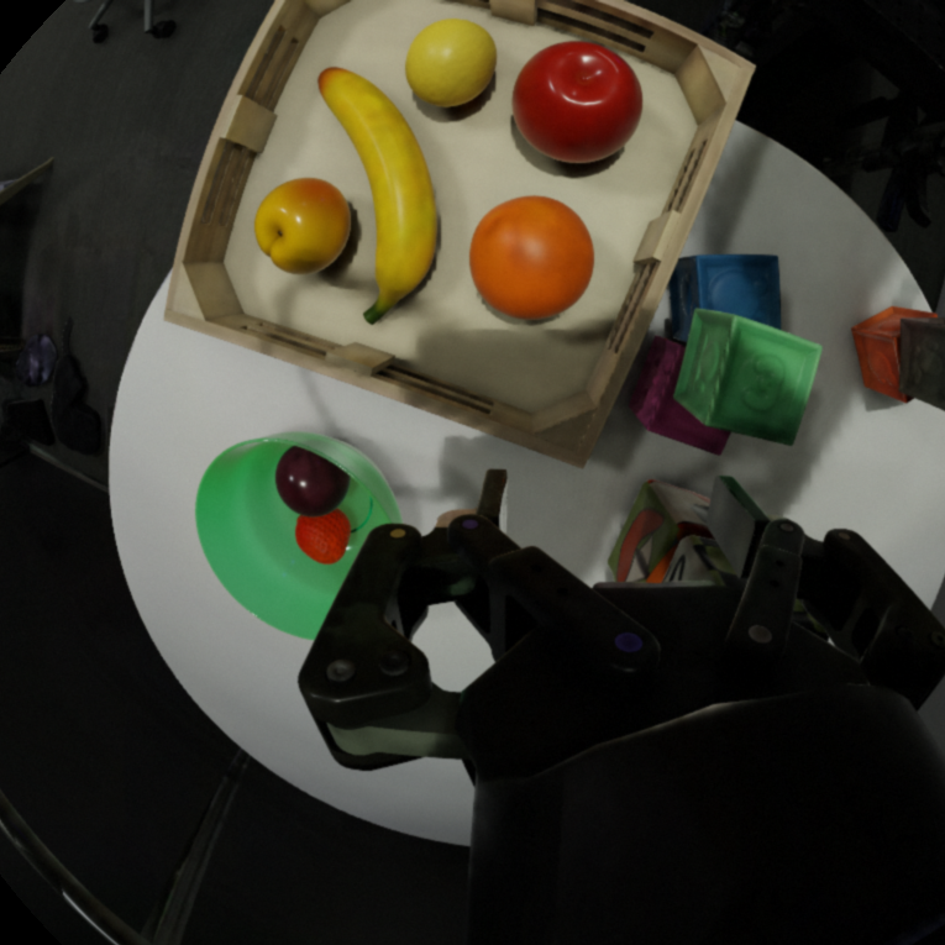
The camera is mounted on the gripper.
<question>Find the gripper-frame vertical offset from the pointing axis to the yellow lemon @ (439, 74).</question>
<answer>up: 20.1 cm</answer>
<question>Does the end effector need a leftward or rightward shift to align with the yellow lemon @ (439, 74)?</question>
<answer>left</answer>
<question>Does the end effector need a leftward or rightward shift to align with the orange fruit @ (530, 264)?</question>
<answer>left</answer>
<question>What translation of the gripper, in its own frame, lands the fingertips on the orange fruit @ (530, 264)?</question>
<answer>left: 3.1 cm, then up: 8.2 cm, then forward: 7.4 cm</answer>
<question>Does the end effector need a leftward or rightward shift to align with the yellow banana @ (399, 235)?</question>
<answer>left</answer>
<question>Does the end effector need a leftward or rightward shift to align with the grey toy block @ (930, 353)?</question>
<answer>right</answer>
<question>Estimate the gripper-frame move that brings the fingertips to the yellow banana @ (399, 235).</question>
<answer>left: 10.4 cm, then up: 10.4 cm, then forward: 10.2 cm</answer>
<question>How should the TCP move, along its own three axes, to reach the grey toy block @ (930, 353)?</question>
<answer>right: 23.0 cm, then up: 6.2 cm, then forward: 6.7 cm</answer>
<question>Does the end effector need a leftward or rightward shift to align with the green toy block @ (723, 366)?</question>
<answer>right</answer>
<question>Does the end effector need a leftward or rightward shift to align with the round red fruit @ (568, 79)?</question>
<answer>left</answer>
